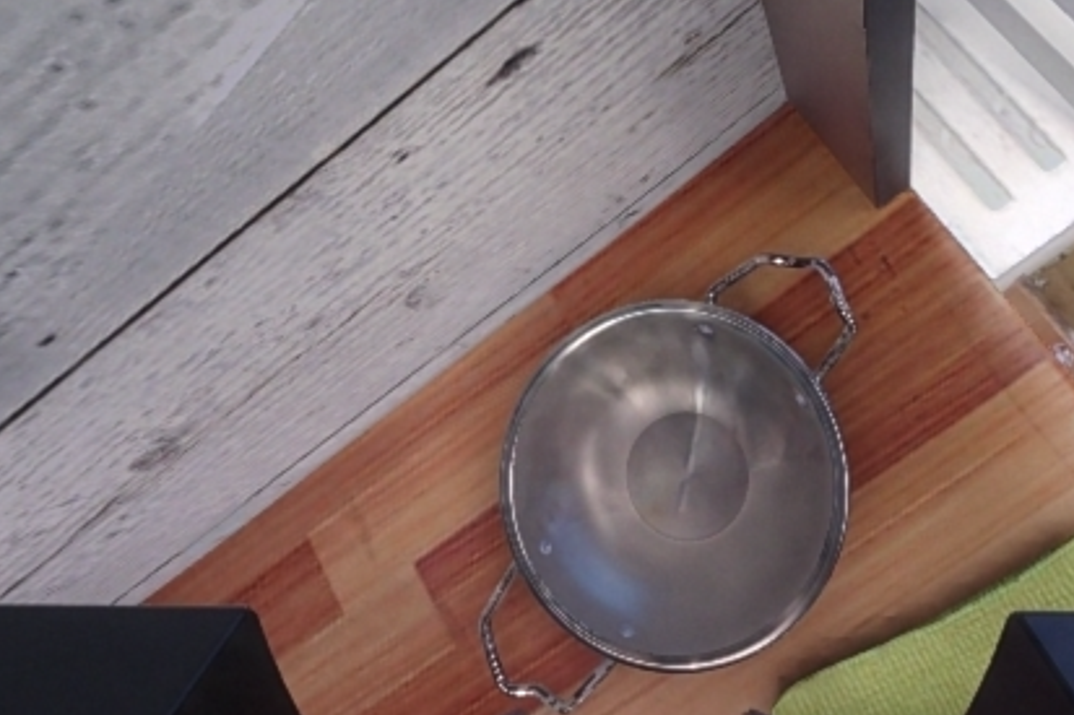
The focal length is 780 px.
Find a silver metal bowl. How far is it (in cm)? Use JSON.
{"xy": [669, 544], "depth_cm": 23.5}
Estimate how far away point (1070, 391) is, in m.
0.214
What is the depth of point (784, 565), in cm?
21.4
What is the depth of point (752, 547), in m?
0.226
